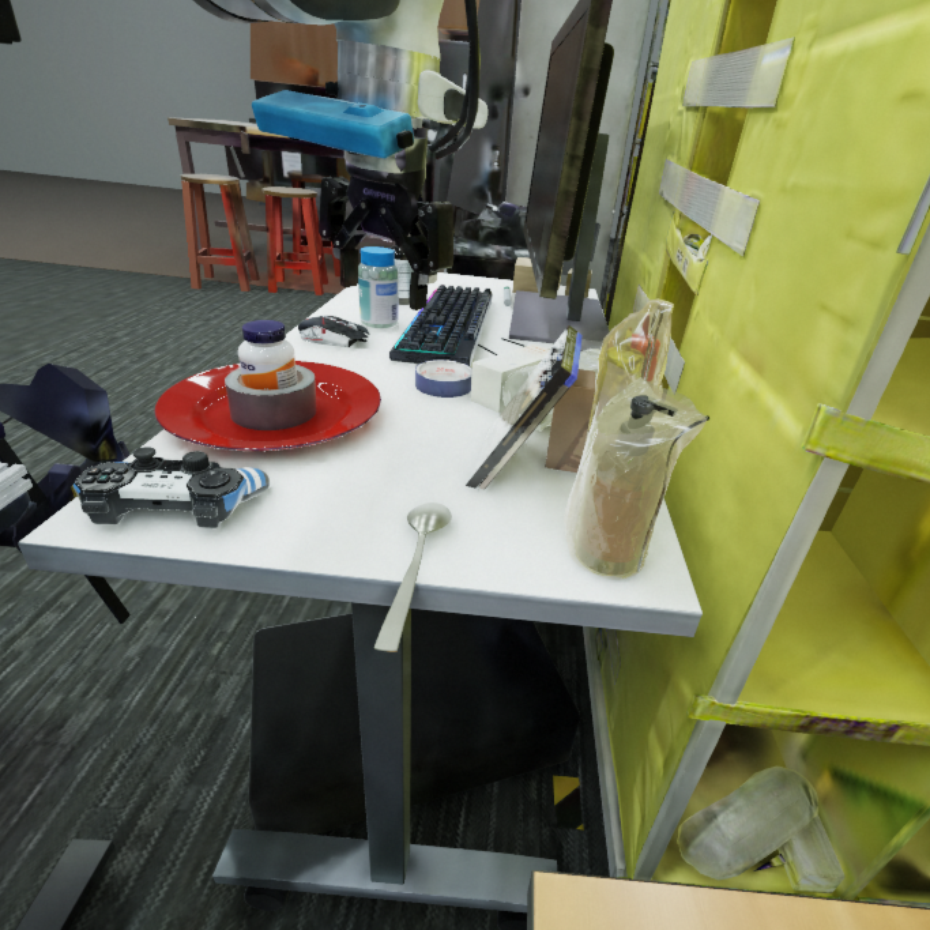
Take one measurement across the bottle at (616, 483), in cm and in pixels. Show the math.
Actual size ~ 17.7 cm
Edge pixels: (580, 566), (660, 386)
Size in pixels = sqrt((660 - 580)**2 + (566 - 386)**2) = 197 px
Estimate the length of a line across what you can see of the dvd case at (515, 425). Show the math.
Actual size ~ 20.1 cm
Edge pixels: (468, 486), (581, 341)
Size in pixels = sqrt((581 - 468)**2 + (486 - 341)**2) = 184 px
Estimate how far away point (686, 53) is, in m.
0.85
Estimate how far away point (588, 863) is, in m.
0.99
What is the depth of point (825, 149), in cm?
42.1
